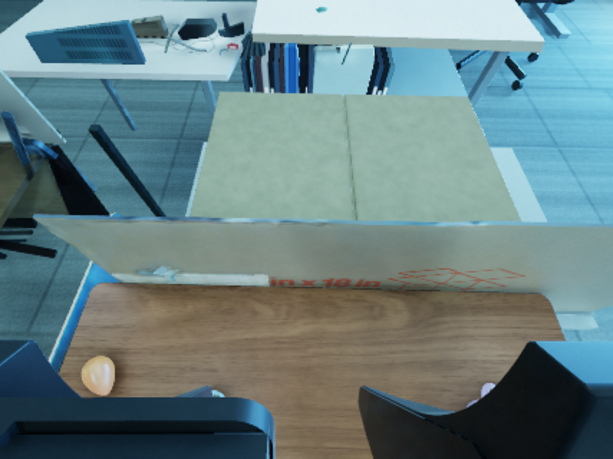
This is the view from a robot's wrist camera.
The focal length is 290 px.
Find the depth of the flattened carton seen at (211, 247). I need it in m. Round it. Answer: roughly 0.30 m
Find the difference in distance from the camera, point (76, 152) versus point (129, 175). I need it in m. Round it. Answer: roughly 0.71 m
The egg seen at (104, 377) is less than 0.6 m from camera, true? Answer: yep
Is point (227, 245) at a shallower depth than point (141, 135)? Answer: yep
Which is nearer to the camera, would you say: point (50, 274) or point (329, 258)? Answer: point (329, 258)
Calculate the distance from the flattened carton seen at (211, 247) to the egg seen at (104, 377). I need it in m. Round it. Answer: roughly 0.20 m
